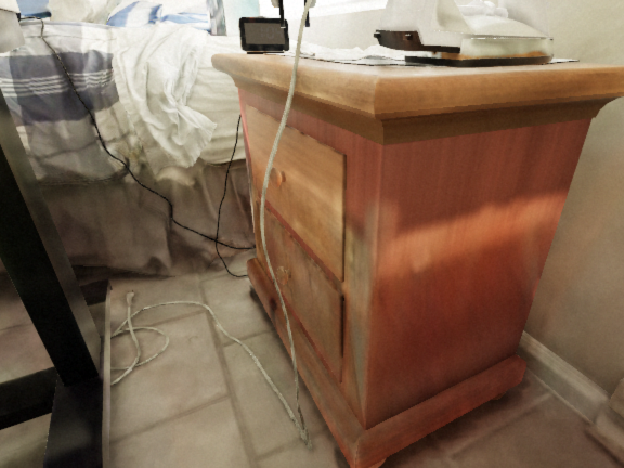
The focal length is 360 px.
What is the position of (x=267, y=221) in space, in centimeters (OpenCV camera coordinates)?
(-9.7, -2.8, 81.7)

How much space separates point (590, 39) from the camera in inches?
21.65

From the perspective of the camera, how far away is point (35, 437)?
2.322 feet

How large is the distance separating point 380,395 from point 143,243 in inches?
33.80

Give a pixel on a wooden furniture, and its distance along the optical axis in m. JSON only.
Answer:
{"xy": [308, 291], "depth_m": 0.655}

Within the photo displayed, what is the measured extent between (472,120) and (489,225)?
0.161 metres

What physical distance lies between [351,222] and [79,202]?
0.852 meters

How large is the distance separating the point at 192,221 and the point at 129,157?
0.253m

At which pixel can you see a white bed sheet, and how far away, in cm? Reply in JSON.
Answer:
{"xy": [147, 89], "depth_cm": 91.4}

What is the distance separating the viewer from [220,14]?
1.127m

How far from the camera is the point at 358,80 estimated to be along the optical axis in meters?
0.307

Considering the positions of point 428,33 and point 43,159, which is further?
point 43,159

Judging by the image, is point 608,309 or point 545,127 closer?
point 545,127

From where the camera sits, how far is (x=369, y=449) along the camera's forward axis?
0.555 metres

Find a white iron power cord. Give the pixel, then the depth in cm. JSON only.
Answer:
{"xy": [285, 116], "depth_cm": 42.8}

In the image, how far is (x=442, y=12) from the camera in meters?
0.354

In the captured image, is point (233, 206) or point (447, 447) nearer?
point (447, 447)

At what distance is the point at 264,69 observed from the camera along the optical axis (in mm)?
513

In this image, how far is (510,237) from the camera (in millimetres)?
509

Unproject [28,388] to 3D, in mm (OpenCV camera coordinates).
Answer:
(-484, 265, 660)
